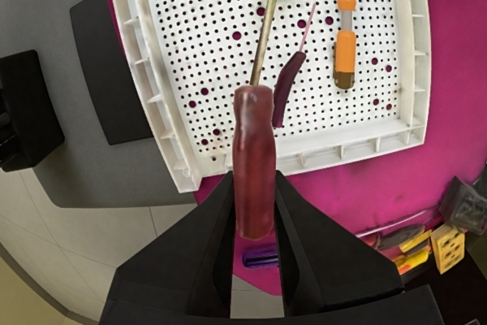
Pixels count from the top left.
From the lens, the dark grey plastic casing located at <454, 210> is about 0.163 meters away.
Relative to the jaws, the side-to-side position of the dark grey plastic casing located at <454, 210> is 0.200 meters to the right.
To line the gripper up with the white perforated plastic panel located at <407, 118>, it needs to move 0.106 meters to the right.
The lateral shift required before the jaws line up with the red black pliers located at <391, 240> is 0.146 meters to the right.
The up/down offset of the purple screwdriver located at <256, 258> from the tool axis, in the gripper's frame, is 0.121 meters down.
For the fingertips to be even with the white perforated plastic panel located at <407, 118>, the arm must advance 0.035 meters.
The approach depth from the fingertips to the purple screwdriver located at <256, 258> is about 0.020 meters.
